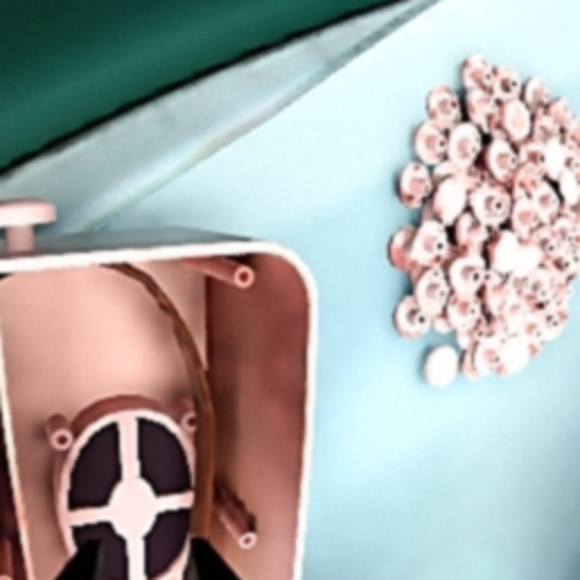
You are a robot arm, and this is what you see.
**the brown strap located at (204, 436) or the spot at (283, 199) nearer to camera**
the brown strap located at (204, 436)

**At what distance from the camera does the spot at (529, 459) appear? A rough figure will do.**
about 28 centimetres

**how much further is the spot at (364, 292) than the spot at (213, 368) from the cam
A rough figure will do.**
about 3 centimetres

**distance from camera to the spot at (409, 168)? A rough figure will do.**
about 20 centimetres

